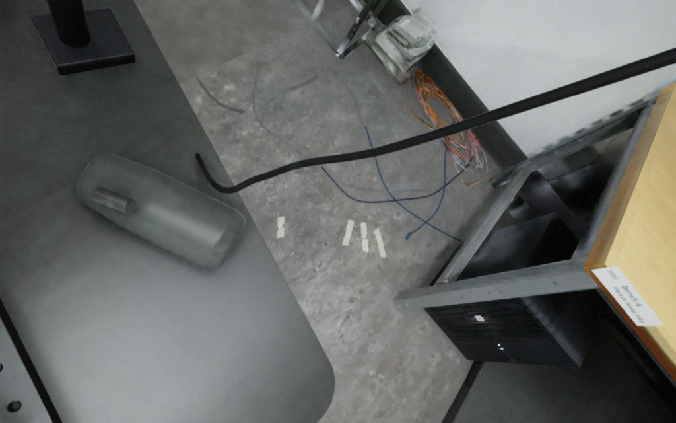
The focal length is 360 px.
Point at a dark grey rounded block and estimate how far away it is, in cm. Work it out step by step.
Location: (203, 236)
Endpoints: (143, 237), (173, 178)
Span in the image = √((173 - 143)² + (237 - 178)²) = 66 px
Physical span ≈ 4.8 cm
Depth = focal length · physical span / span in the image = 360 · 4.8 / 66 = 26.2 cm
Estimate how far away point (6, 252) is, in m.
0.250
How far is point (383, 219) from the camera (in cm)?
144.6
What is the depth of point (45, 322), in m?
0.247
